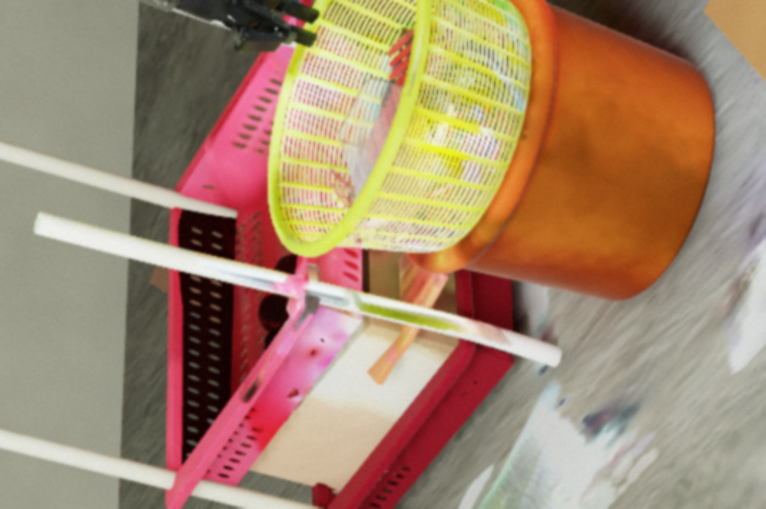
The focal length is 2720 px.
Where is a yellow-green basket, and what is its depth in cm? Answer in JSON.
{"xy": [490, 7], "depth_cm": 336.6}
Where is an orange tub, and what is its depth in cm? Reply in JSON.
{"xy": [604, 113], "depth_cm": 324.2}
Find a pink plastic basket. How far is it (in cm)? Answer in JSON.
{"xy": [374, 302], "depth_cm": 345.0}
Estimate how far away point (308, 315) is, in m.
3.43
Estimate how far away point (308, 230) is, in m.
3.35
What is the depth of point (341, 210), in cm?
341.0
